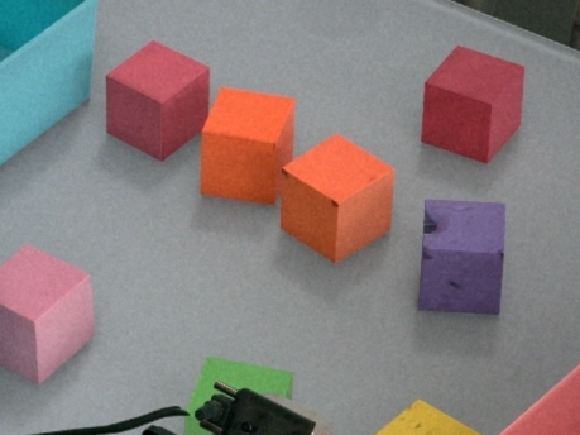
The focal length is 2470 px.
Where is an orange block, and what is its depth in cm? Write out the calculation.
Location: (350, 189)
Endpoints: (306, 245), (366, 151)
Apparent size = √((366 − 306)² + (245 − 151)²) = 112 px
Actual size ≈ 8.3 cm
Distance = focal length × actual size / apparent size = 2470 × 8.3 / 112 = 183.0 cm
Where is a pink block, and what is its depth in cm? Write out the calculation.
Location: (25, 325)
Endpoints: (9, 369), (62, 261)
Apparent size = √((62 − 9)² + (369 − 261)²) = 120 px
Actual size ≈ 8.5 cm
Distance = focal length × actual size / apparent size = 2470 × 8.5 / 120 = 175.0 cm
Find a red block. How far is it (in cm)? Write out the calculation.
Location: (139, 115)
Endpoints: (132, 146), (179, 52)
Apparent size = √((179 − 132)² + (146 − 52)²) = 105 px
Actual size ≈ 8.2 cm
Distance = focal length × actual size / apparent size = 2470 × 8.2 / 105 = 192.9 cm
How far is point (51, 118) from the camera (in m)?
1.961
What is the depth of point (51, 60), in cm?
192.0
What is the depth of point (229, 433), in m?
1.221
